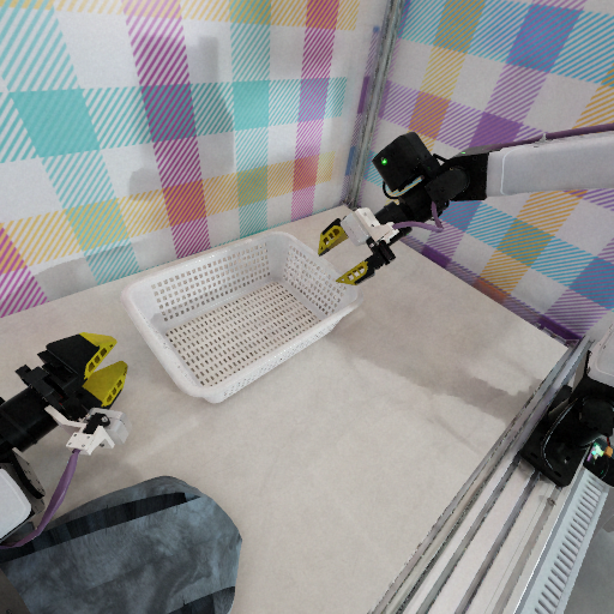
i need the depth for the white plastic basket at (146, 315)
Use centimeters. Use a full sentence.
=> The distance from the camera to the white plastic basket at (146, 315) is 55.8 centimeters.
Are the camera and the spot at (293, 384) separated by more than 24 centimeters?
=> Yep
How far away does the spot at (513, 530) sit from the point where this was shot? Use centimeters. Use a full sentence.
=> From the lens, the spot at (513, 530) is about 43.9 centimeters away.
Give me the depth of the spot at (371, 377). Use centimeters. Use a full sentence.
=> In this image, the depth of the spot at (371, 377) is roughly 58.7 centimeters.
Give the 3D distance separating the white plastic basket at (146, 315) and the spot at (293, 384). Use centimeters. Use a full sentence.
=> Taking depth into account, the white plastic basket at (146, 315) and the spot at (293, 384) are 28.0 centimeters apart.
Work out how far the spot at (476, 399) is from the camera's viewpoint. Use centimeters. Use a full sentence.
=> The spot at (476, 399) lies at roughly 57.9 centimeters from the camera.
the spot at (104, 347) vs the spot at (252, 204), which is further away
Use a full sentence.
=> Between the spot at (104, 347) and the spot at (252, 204), the greater distance from the camera belongs to the spot at (252, 204).
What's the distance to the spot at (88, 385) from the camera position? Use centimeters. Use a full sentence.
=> From the lens, the spot at (88, 385) is about 43.7 centimeters away.
